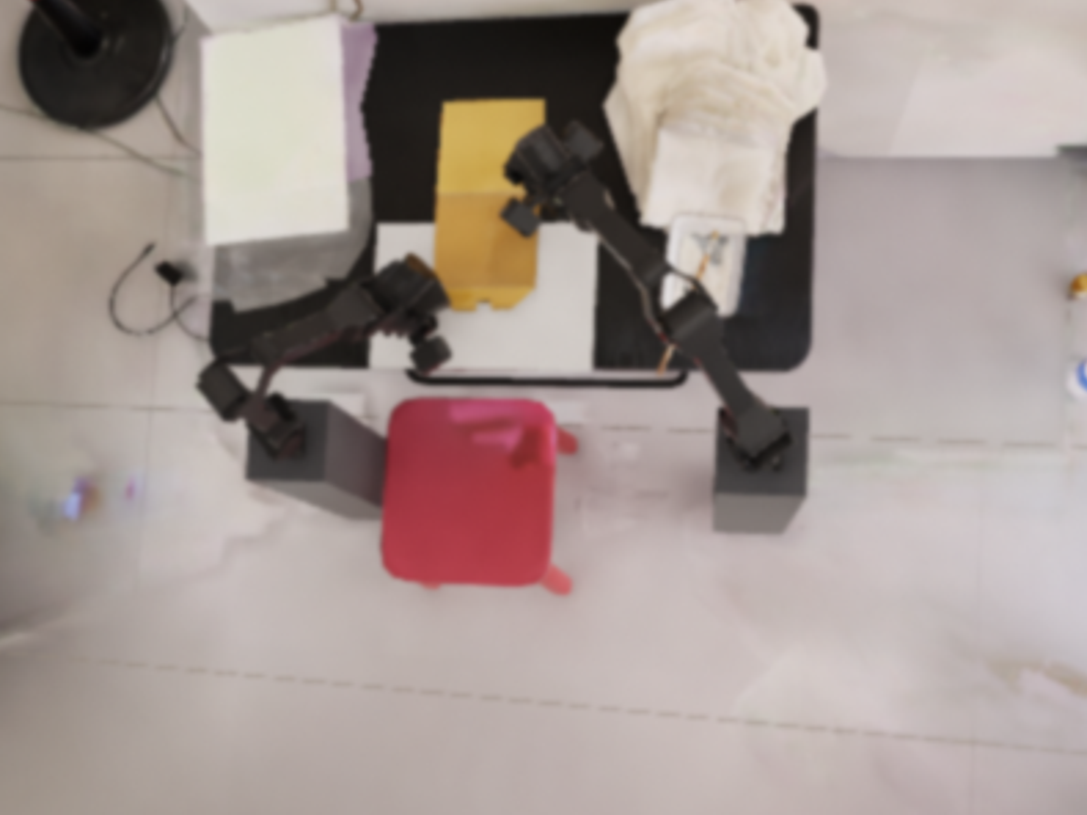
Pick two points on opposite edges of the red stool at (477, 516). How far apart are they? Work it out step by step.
Physical size ≈ 34.7 cm
Edge pixels: (475, 585), (483, 399)
Size in the image = sqrt((483 - 475)^2 + (585 - 399)^2) = 186 px
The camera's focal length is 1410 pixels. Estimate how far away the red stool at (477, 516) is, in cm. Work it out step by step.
Depth = focal length * physical size / size in the image = 1410 * 34.7 / 186 = 263.0 cm
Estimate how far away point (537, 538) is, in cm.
258.7
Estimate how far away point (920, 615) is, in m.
2.831
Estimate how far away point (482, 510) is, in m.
2.616
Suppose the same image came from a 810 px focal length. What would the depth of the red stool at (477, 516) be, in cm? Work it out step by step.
Depth = focal length * physical size / size in the image = 810 * 34.7 / 186 = 151.1 cm
